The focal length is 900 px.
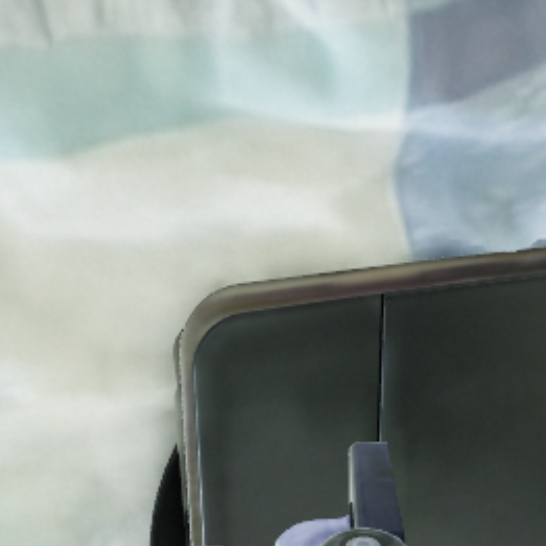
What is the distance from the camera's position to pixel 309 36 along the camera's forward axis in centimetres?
23.0

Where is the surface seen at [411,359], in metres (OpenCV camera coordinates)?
(0.042, 0.026, 0.270)

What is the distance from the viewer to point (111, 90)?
219 mm

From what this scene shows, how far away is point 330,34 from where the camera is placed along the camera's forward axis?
0.231m

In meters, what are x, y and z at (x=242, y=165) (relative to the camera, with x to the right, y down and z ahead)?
(-0.007, -0.027, 0.235)

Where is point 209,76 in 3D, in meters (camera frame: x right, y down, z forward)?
(-0.015, -0.047, 0.228)

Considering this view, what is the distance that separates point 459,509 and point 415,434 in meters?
0.037

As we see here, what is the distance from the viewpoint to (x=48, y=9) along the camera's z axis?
21.0 cm

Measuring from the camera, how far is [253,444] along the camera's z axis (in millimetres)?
255

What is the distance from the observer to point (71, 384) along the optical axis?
0.777 ft

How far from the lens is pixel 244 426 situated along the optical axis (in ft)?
0.829

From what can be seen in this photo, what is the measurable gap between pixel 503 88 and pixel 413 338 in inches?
2.97

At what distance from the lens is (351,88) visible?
237mm

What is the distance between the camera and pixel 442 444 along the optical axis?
0.283 m

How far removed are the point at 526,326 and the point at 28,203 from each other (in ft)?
0.515
